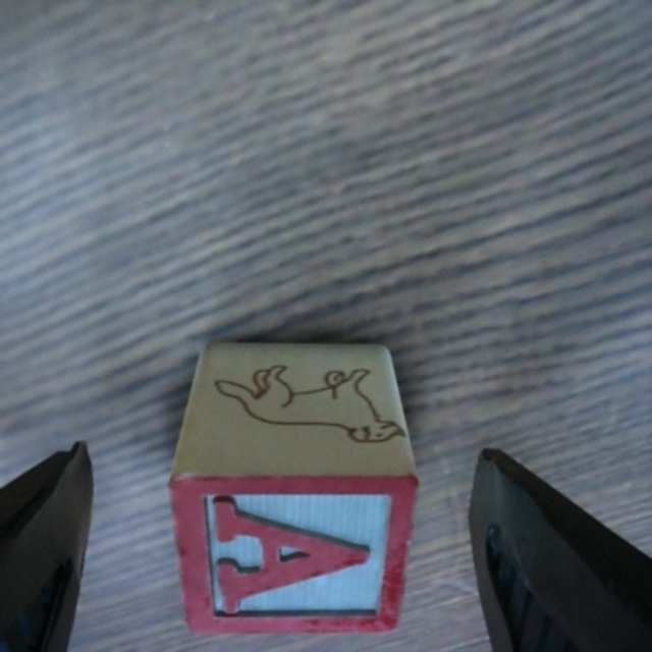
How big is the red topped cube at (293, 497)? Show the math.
Actual span ≈ 4.1 cm
Endpoints: (293, 343), (293, 633)
Span in the image = 633 − 343 = 290 px
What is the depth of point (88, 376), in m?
0.10
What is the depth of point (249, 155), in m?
0.09
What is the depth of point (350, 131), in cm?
8.6
